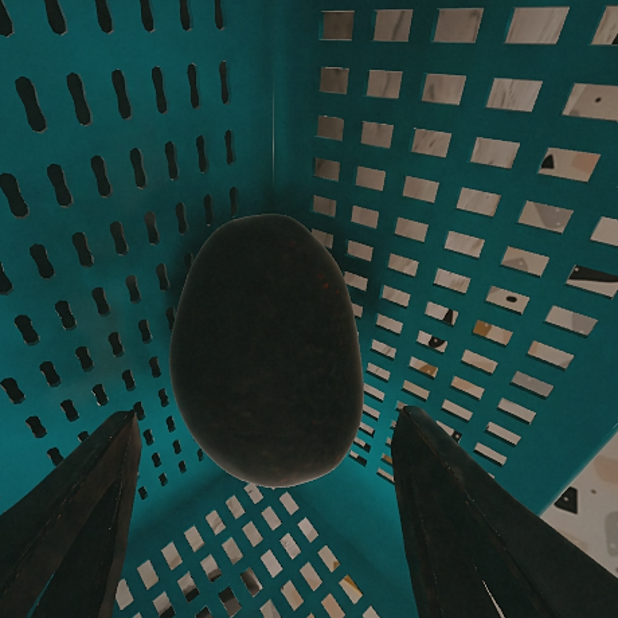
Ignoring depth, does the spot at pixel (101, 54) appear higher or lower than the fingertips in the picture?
higher

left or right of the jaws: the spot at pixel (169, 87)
left

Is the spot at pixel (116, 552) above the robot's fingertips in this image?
no

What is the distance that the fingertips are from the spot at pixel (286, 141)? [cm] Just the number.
8.1

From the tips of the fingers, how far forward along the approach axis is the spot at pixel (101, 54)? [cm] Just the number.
2.7

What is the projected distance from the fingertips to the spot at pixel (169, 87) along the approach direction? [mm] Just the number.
36

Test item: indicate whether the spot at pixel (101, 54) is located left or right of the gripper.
left

